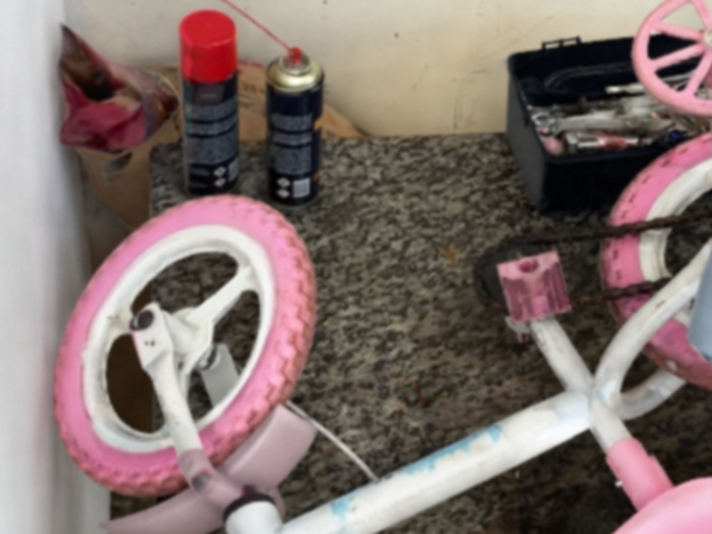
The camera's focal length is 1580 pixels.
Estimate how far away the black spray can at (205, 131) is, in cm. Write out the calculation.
Real size ≈ 5.4 cm
Opposite edges: (181, 132), (239, 130)
Apparent size = √((239 − 181)² + (132 − 130)²) = 58 px
Depth = focal length × real size / apparent size = 1580 × 5.4 / 58 = 147.1 cm
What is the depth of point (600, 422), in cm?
123.1
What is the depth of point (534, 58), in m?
1.59
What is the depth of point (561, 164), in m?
1.50
